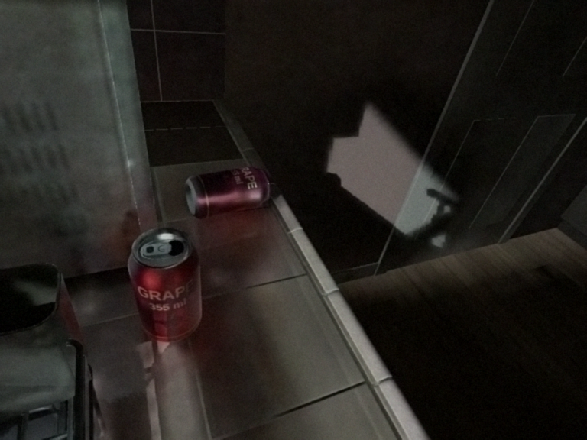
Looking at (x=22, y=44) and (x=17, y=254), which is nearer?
(x=22, y=44)

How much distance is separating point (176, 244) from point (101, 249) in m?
0.12

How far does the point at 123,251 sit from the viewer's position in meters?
0.42

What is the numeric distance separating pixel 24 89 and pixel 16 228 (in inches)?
5.71

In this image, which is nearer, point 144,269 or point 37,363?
point 37,363

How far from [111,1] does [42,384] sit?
0.29 metres

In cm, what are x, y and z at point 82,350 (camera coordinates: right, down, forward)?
(-14.9, 9.2, 25.1)

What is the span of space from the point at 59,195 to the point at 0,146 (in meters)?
0.06

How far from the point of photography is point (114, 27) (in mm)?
277

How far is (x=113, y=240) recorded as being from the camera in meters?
0.40

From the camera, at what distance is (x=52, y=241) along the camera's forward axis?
0.38 meters

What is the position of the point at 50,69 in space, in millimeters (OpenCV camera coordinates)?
(-190, -117, 278)

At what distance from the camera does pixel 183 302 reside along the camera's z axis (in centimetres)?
35.3

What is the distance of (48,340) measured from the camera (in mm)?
236

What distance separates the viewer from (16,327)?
284 millimetres

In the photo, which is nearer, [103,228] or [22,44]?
[22,44]

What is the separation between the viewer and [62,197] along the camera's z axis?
34.8cm
